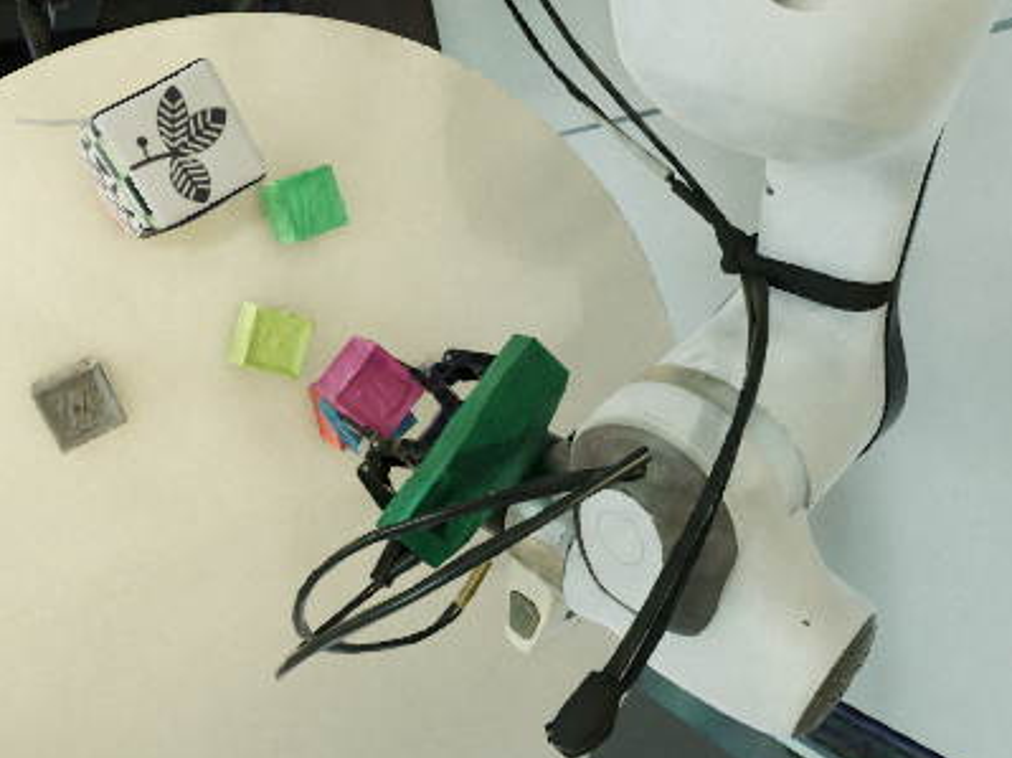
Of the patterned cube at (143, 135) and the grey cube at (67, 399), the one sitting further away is the grey cube.
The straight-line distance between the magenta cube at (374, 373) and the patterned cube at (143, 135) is 23.8 centimeters.
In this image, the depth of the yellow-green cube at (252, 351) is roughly 69.9 centimeters.
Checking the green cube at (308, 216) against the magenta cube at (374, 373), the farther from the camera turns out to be the green cube.
